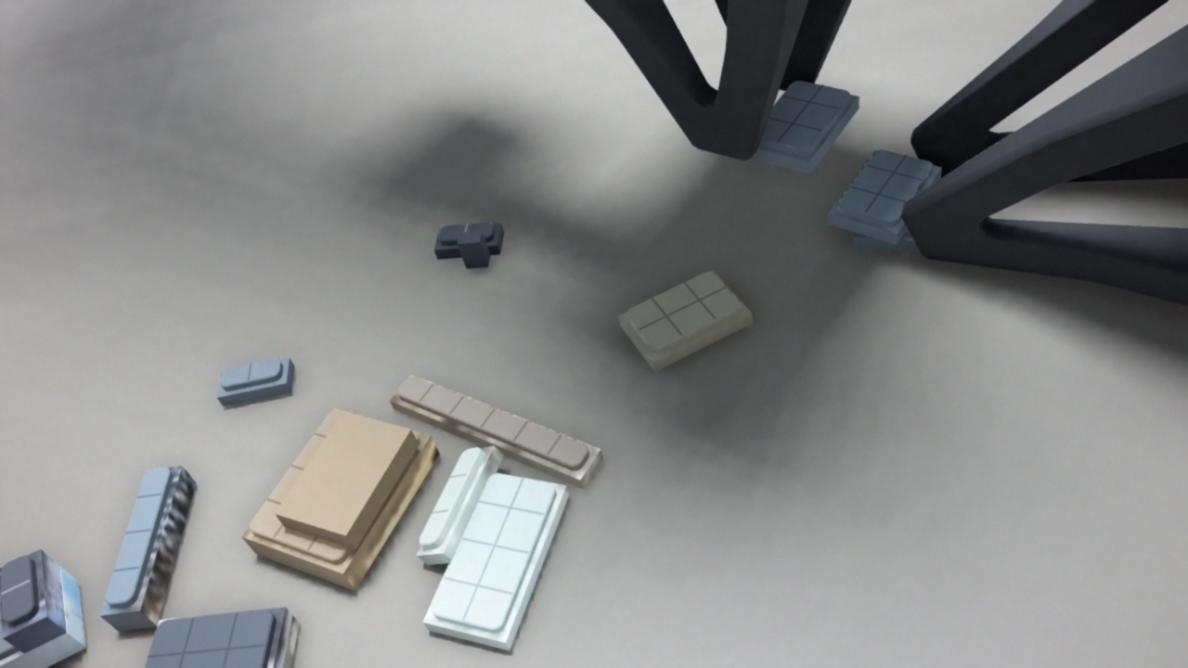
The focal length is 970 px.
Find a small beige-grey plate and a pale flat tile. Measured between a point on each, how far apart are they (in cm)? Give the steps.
Small beige-grey plate: at (683, 317), depth ~ 20.4 cm
Pale flat tile: at (512, 507), depth ~ 17.9 cm
Gap in the image plane ~ 4.9 cm
Depth gap = 20.4 - 17.9 = 2.5 cm
Straight-line distance = sqrt(gap in the image plane**2 + depth gap**2) = sqrt(4.9**2 + 2.5**2) = 5.5 cm
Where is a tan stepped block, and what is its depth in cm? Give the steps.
Pixel: (360, 461)
Edge pixels: (312, 536), (381, 421)
Apparent size = sqrt((381 - 312)**2 + (536 - 421)**2) = 134 px
Actual size ~ 2.5 cm
Depth = focal length * actual size / apparent size = 970 * 2.5 / 134 = 18.1 cm
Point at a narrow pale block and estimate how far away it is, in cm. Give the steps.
Pixel: (479, 461)
Edge pixels: (427, 564), (486, 447)
Apparent size = sqrt((486 - 427)**2 + (564 - 447)**2) = 131 px
Actual size ~ 2.5 cm
Depth = focal length * actual size / apparent size = 970 * 2.5 / 131 = 18.5 cm
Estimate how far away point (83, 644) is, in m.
0.18
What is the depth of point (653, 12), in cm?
18.9
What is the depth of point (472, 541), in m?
0.17
